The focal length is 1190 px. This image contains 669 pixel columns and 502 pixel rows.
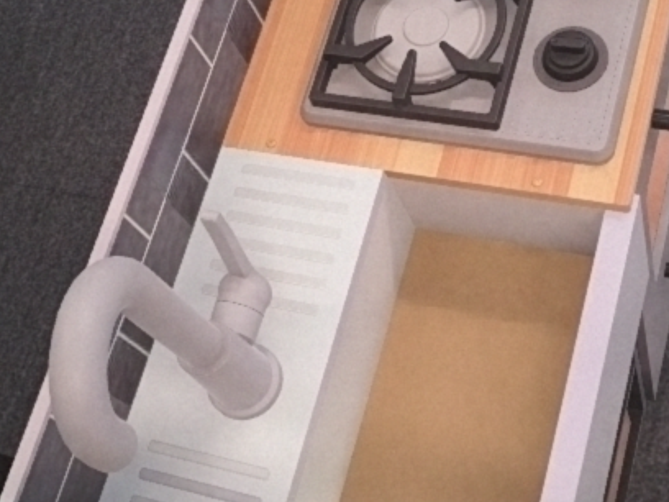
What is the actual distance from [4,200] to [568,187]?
96.4cm

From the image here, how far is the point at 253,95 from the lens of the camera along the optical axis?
84.1 cm

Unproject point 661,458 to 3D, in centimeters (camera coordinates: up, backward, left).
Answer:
(-20.5, -118.2, -32.4)

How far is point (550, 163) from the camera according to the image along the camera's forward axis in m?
0.76

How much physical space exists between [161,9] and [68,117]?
189 millimetres

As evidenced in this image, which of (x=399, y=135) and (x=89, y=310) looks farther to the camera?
(x=399, y=135)

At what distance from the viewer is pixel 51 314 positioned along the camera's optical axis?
1442mm

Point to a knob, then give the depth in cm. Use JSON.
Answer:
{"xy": [564, 56], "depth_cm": 75.4}

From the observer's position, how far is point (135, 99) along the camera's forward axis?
1.53 m

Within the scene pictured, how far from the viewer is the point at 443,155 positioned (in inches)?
30.76

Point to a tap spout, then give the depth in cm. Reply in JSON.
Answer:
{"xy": [72, 356], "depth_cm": 54.4}

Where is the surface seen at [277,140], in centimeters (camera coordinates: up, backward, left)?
(7.6, -82.1, 3.9)

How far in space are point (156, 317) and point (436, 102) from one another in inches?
10.49

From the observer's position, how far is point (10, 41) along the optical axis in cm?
162.6

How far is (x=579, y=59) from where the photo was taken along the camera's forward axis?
75.0cm

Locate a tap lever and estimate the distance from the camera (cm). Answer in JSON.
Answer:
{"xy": [243, 286], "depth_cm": 72.0}

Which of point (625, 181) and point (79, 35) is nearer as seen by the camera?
point (625, 181)

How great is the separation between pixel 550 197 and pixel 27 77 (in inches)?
40.21

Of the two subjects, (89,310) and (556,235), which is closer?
(89,310)

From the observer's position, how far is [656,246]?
1.03 m
